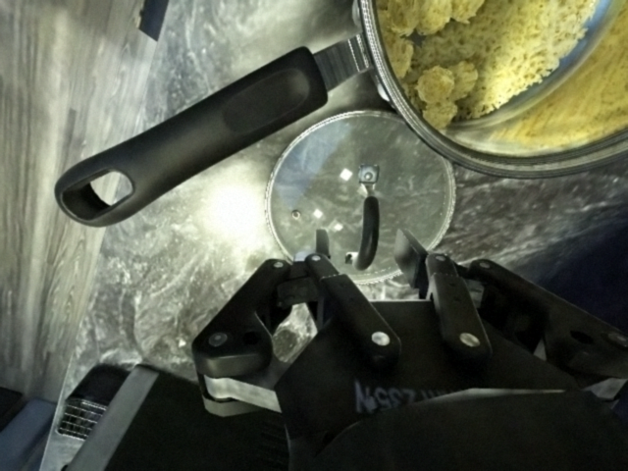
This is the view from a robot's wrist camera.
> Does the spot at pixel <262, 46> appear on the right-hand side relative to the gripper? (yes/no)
no
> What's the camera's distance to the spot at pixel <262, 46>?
18.1 cm
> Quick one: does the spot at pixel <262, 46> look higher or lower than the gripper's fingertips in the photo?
higher
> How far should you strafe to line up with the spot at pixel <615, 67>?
right 13.9 cm
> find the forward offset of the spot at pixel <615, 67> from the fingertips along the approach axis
1.2 cm
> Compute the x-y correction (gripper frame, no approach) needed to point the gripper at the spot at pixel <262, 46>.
left 6.7 cm, up 12.2 cm
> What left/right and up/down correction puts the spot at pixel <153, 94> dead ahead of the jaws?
left 15.4 cm, up 9.3 cm
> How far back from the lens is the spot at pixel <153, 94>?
19.7 cm
